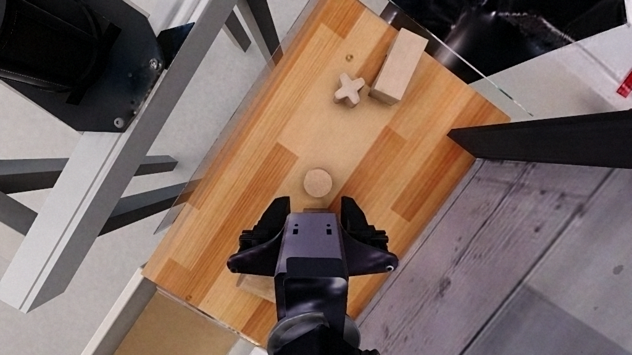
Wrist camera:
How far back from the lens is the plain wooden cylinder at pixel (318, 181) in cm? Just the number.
22.9

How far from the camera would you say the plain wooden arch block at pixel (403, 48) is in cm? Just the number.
21.5

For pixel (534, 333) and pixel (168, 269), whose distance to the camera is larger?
pixel (168, 269)

